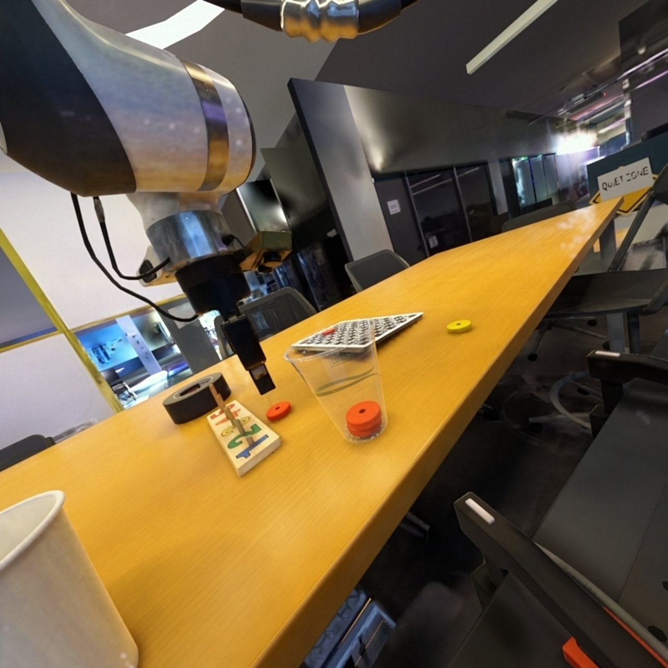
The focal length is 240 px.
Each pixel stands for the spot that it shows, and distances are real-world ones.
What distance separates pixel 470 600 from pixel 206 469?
3.562ft

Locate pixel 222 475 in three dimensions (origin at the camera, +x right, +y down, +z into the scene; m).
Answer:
(-0.127, 0.161, 0.278)

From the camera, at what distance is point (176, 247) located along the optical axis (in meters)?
0.26

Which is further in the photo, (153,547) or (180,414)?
(180,414)

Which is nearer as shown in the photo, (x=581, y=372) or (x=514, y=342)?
(x=514, y=342)

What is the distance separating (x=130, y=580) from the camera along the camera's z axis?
195 millimetres

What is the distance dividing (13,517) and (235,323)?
7.36 inches

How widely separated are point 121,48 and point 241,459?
13.52 inches

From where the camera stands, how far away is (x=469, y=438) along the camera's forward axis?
1425mm

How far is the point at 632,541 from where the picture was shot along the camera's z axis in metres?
0.15

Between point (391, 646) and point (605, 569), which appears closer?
point (605, 569)

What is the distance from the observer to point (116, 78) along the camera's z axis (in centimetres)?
15.1

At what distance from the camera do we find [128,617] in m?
0.17

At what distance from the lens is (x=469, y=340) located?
363mm

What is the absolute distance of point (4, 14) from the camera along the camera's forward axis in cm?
11.8

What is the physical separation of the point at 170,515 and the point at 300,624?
0.18 meters

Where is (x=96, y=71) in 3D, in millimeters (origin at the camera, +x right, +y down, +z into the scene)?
(-140, -154, 144)
